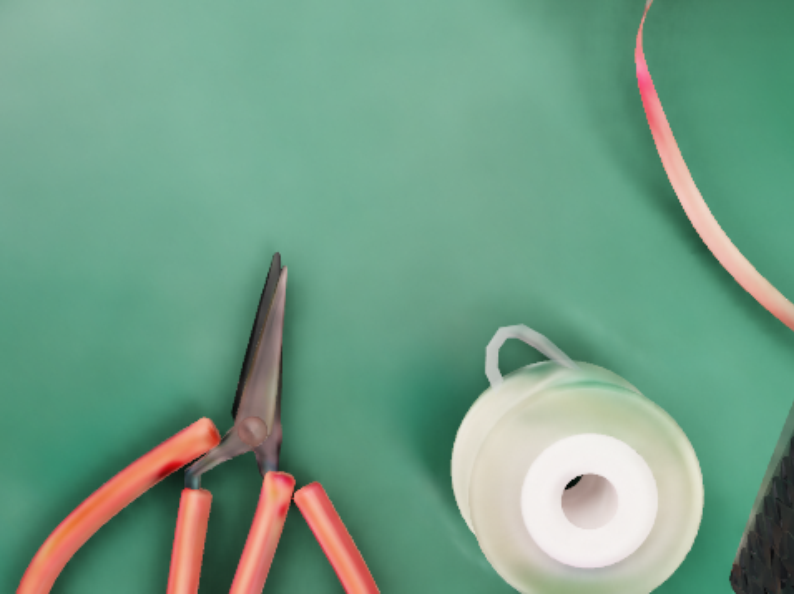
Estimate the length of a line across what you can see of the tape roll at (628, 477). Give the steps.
Real span ≈ 5.2 cm
Edge pixels: (460, 425), (690, 547)
Apparent span = √((690 − 460)² + (547 − 425)²) = 260 px
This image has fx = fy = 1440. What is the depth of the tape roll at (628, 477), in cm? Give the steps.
Distance from the camera = focal length × real span / apparent span = 1440 × 5.2 / 260 = 28.8 cm
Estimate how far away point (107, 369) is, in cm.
31.8
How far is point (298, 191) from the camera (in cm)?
31.5
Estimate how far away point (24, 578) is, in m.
0.315
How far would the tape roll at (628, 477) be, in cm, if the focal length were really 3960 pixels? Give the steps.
Distance from the camera = focal length × real span / apparent span = 3960 × 5.2 / 260 = 79.2 cm
